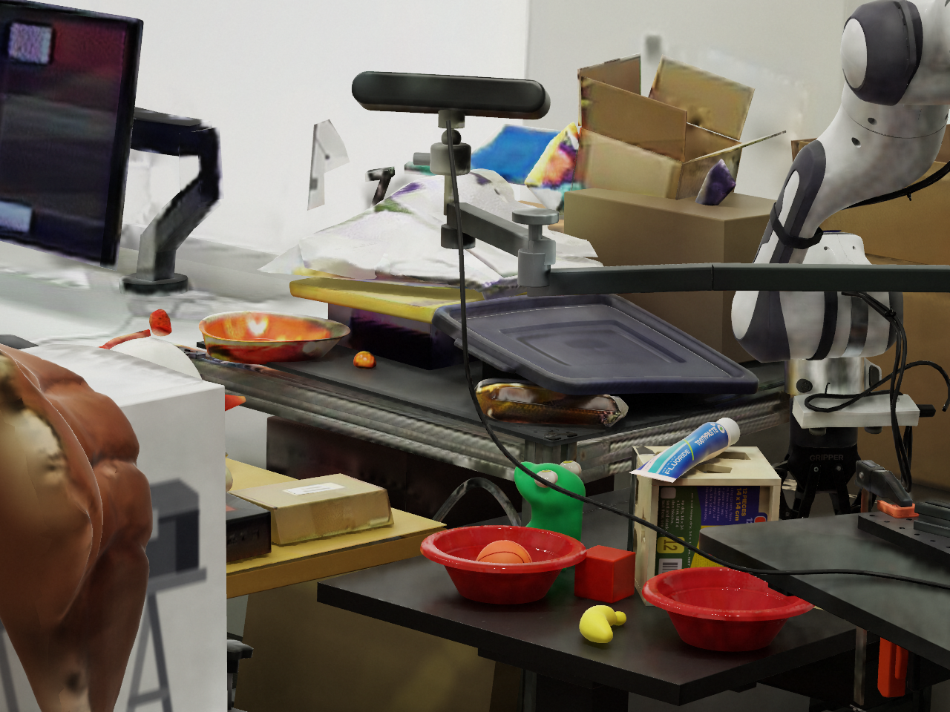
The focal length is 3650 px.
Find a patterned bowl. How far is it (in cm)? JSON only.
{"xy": [291, 345], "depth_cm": 453.6}
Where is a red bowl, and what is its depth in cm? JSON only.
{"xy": [450, 545], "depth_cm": 391.1}
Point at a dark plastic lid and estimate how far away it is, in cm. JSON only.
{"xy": [522, 334], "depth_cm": 443.8}
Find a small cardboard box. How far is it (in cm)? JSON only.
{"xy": [314, 503], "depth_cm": 396.5}
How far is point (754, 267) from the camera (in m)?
3.037
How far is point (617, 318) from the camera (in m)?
4.590
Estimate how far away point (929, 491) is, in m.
4.372
